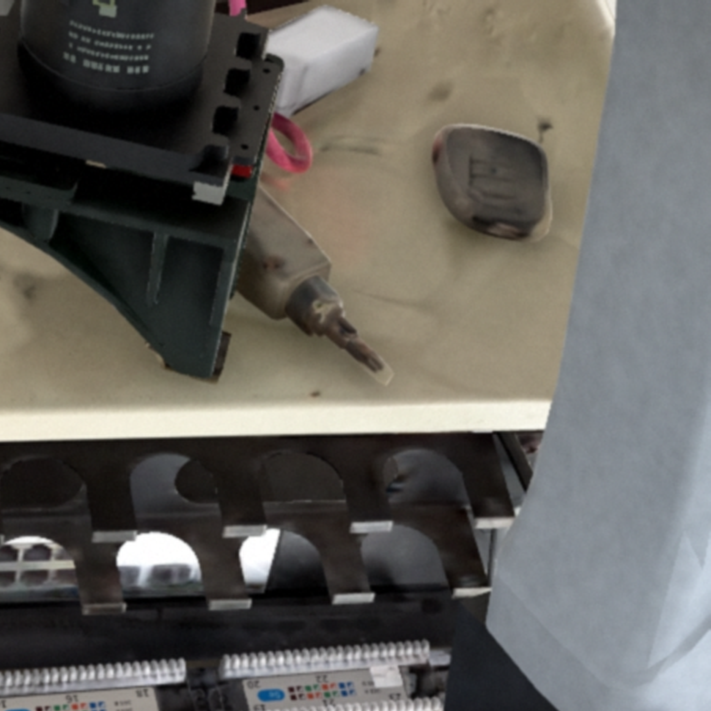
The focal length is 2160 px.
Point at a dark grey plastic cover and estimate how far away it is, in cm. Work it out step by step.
Location: (491, 170)
Edges: (436, 183), (548, 183)
Apparent span = 548 - 436 = 112 px
Actual span ≈ 4.3 cm
Distance = focal length * actual span / apparent span = 2160 * 4.3 / 112 = 82.9 cm
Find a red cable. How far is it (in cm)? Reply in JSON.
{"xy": [298, 161], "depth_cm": 78.5}
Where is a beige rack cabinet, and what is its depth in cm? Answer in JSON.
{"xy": [395, 422], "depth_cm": 73.8}
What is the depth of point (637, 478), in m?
0.418
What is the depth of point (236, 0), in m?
0.796
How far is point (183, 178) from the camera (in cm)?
63.5
